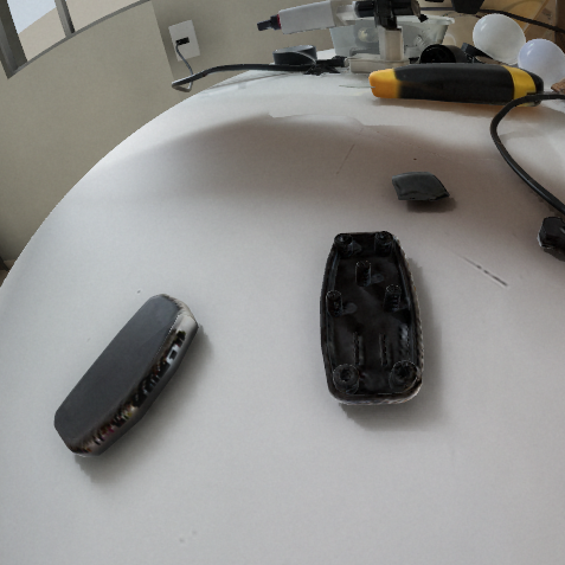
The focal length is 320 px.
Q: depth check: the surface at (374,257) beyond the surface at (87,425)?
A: yes
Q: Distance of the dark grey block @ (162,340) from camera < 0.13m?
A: yes
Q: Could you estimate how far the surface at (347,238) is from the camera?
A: 0.088m
